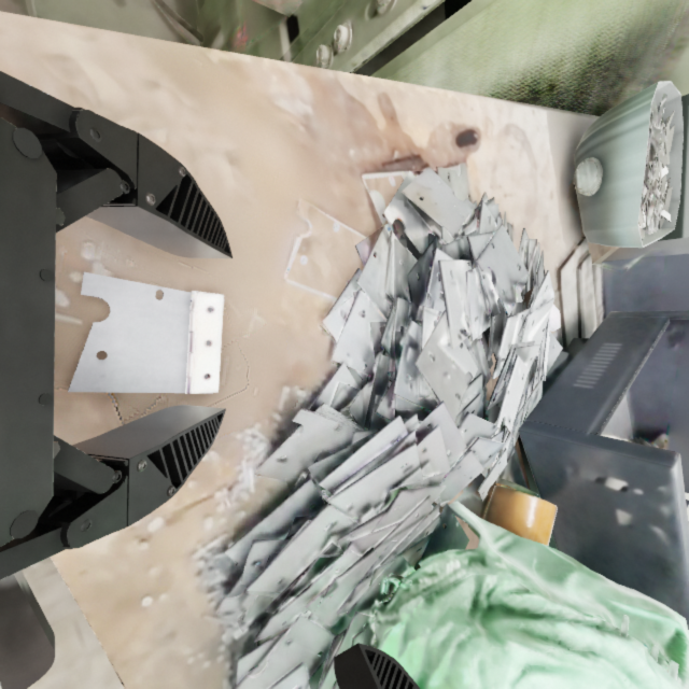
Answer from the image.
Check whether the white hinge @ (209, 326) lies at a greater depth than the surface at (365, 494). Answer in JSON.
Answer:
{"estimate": false}
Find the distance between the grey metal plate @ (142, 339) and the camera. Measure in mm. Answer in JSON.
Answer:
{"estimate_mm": 181}
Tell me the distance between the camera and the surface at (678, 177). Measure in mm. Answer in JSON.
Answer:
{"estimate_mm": 652}
